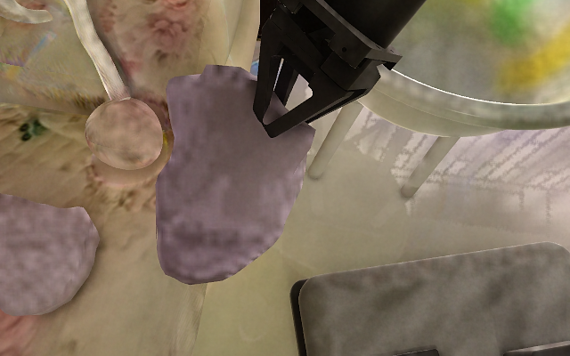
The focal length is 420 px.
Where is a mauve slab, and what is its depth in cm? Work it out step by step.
Position in the image: (225, 196)
Edge pixels: (221, 281), (245, 70)
Span in pixels = sqrt((245 - 221)**2 + (281 - 70)**2) = 212 px
Real span ~ 14.6 cm
Distance from the camera = focal length * real span / span in pixels = 420 * 14.6 / 212 = 28.9 cm
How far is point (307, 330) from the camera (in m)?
0.639
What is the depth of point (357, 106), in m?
0.674
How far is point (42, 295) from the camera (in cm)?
36.8
